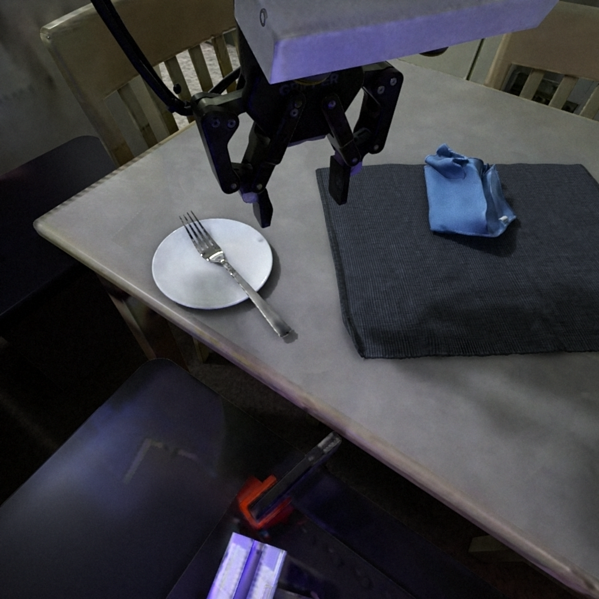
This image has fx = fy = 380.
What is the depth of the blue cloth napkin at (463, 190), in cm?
49.3
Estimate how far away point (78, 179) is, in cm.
101.2
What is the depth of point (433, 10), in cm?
14.1
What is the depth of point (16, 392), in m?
1.128
